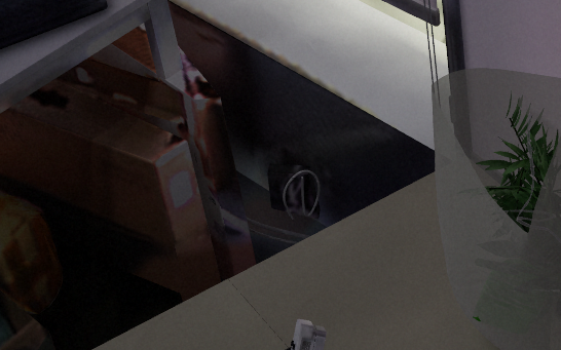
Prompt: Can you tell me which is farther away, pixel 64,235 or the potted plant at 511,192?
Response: pixel 64,235

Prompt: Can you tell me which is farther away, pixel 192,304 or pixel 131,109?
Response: pixel 131,109

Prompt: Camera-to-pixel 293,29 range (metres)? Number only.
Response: 3.16

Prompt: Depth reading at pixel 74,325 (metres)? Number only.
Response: 3.07

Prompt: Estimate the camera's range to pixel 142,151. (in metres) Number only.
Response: 2.88

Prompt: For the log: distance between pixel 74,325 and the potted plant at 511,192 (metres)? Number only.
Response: 1.45

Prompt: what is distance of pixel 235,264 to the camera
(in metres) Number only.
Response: 3.14

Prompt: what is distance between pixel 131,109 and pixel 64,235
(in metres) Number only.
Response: 0.31

